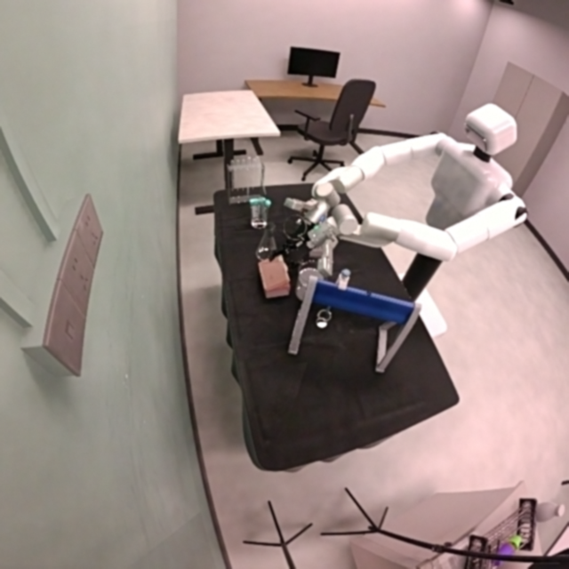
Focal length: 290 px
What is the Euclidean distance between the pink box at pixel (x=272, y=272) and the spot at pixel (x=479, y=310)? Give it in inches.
Approximately 77.2 inches.

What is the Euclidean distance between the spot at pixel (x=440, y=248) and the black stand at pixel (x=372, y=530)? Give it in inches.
Approximately 44.9 inches.

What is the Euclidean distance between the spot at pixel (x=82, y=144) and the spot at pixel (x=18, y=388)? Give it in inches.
Approximately 16.9 inches.

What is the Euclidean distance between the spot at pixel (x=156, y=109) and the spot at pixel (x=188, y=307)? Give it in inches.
Approximately 47.2 inches.

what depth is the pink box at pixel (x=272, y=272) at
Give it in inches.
Approximately 36.5 inches.

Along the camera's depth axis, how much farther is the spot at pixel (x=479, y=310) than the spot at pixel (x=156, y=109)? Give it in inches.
Approximately 29.3 inches.

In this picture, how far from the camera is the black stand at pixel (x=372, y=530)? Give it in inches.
Approximately 33.4 inches.

